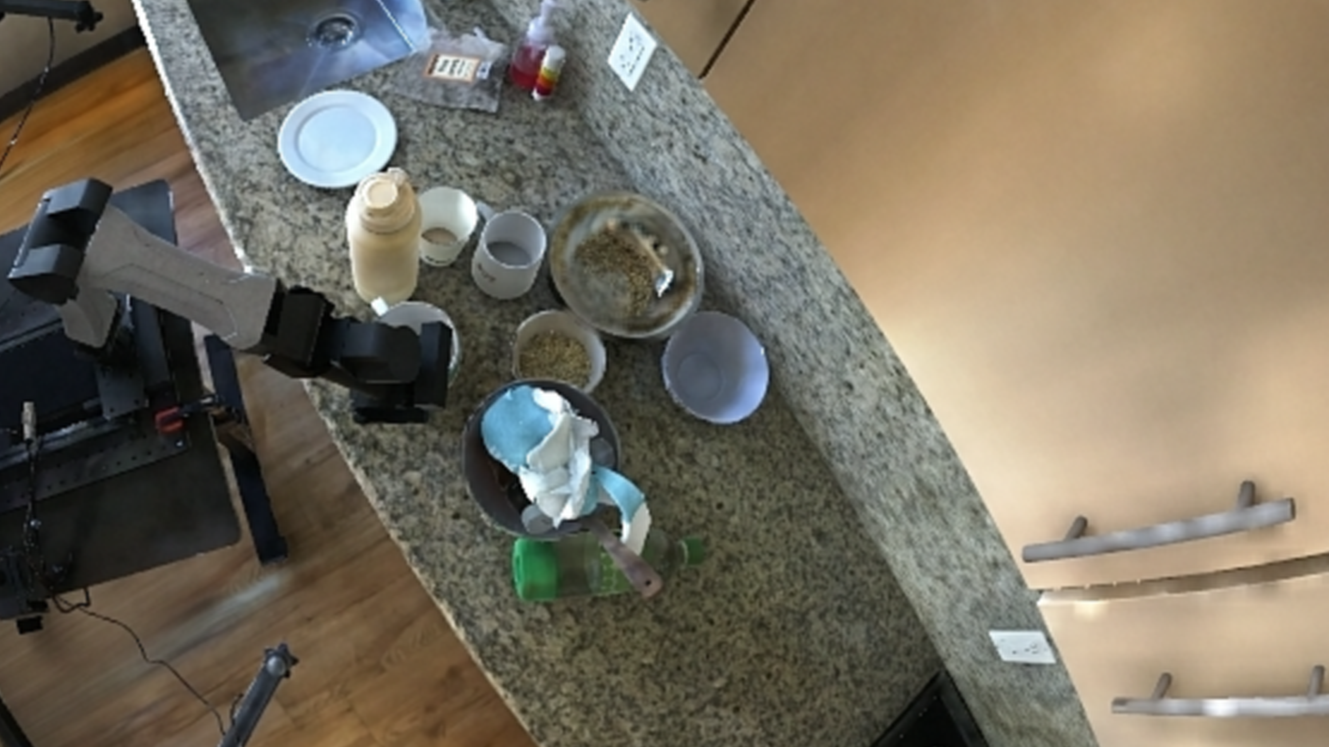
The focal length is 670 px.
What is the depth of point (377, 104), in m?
1.012
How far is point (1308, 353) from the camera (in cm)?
16.7
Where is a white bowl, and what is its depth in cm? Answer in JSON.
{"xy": [695, 362], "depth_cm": 101.9}
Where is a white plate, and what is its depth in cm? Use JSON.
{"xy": [326, 123], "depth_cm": 98.8}
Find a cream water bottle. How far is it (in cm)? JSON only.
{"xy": [384, 271], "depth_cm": 80.6}
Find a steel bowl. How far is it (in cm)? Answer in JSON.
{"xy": [590, 312], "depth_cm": 99.9}
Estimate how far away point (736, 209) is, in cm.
91.9
